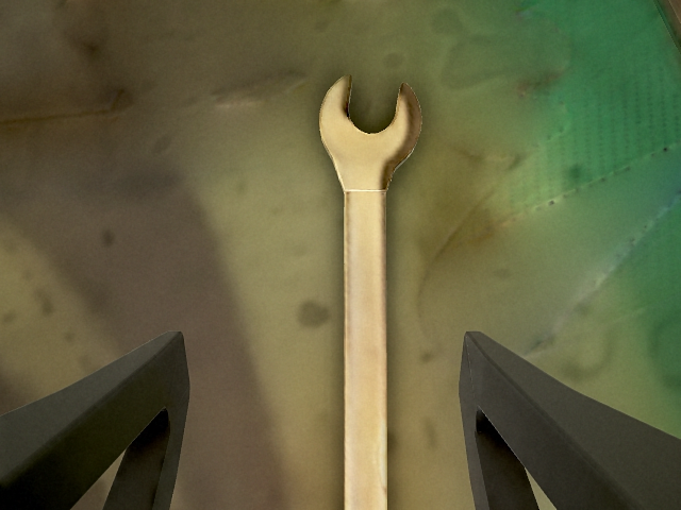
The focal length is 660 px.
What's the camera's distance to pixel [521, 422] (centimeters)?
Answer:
Maybe 8.4 cm.
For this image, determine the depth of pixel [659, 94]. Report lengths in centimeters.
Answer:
It's 21.4 cm away.
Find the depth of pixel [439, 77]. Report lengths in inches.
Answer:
It's roughly 8.5 in from the lens.
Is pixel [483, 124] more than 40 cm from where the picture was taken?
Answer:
No.
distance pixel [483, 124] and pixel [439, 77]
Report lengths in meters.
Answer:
roughly 0.021 m
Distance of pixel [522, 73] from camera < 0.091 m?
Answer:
No.
